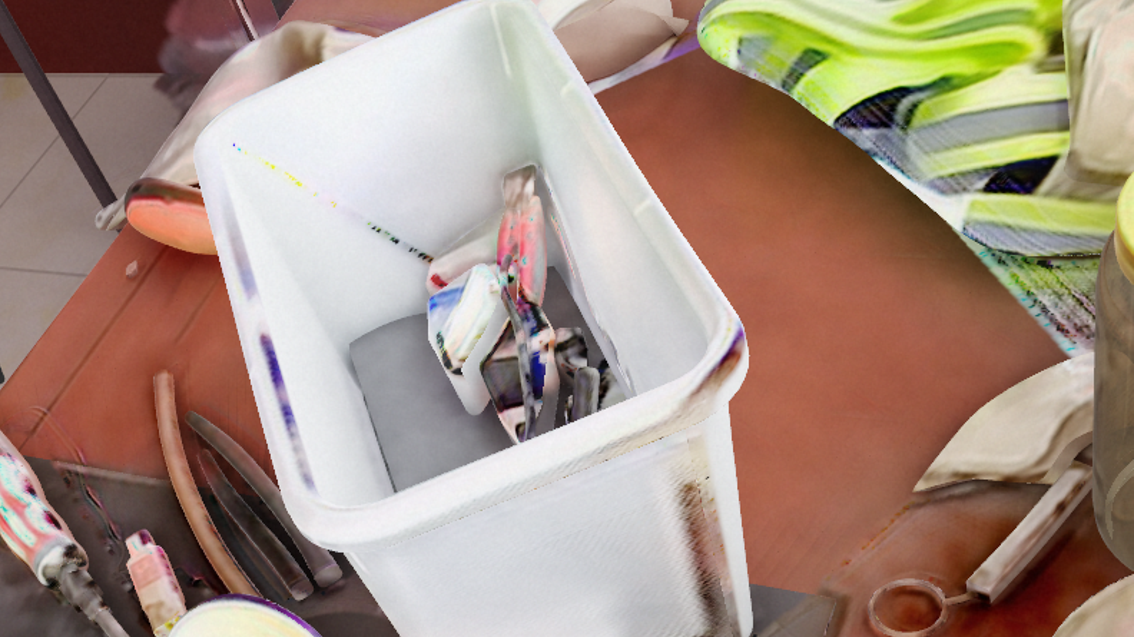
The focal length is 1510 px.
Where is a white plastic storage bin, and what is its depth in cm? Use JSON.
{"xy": [352, 231], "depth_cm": 63.8}
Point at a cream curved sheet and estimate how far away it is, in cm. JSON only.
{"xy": [1025, 427], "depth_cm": 54.7}
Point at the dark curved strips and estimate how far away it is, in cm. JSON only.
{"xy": [272, 498], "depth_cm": 64.9}
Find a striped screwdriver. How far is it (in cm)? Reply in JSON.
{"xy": [42, 536], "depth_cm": 66.2}
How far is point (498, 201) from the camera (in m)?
0.645
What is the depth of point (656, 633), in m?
0.516
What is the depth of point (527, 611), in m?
0.488
